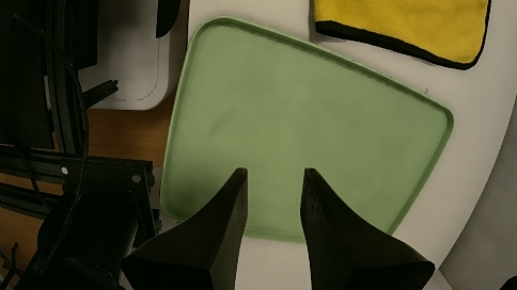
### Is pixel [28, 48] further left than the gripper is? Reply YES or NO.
YES.

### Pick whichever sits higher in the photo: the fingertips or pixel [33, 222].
The fingertips.

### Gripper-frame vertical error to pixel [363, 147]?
7.7 cm down.

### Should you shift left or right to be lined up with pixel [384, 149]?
Right.

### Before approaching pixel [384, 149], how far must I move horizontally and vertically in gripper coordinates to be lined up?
14.7 cm right / 8.3 cm down.

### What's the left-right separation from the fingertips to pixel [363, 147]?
11.5 cm right.

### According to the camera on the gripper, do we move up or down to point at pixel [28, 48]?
Up.

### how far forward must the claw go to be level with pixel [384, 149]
18.9 cm.

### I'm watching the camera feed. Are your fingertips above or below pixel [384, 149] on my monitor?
Below.

